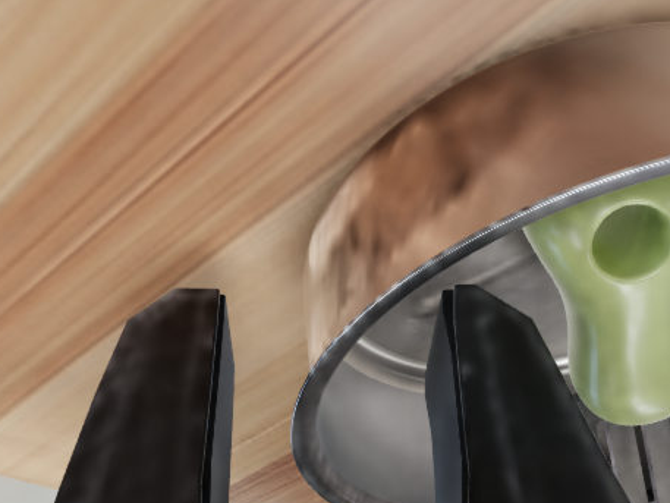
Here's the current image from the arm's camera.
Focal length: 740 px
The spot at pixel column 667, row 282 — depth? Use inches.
3.9

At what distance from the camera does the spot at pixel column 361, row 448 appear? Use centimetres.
13.0

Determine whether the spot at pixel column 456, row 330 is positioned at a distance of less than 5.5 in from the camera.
yes

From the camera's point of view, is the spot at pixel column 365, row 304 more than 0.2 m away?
no

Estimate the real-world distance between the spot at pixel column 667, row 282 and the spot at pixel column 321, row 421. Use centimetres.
5.3

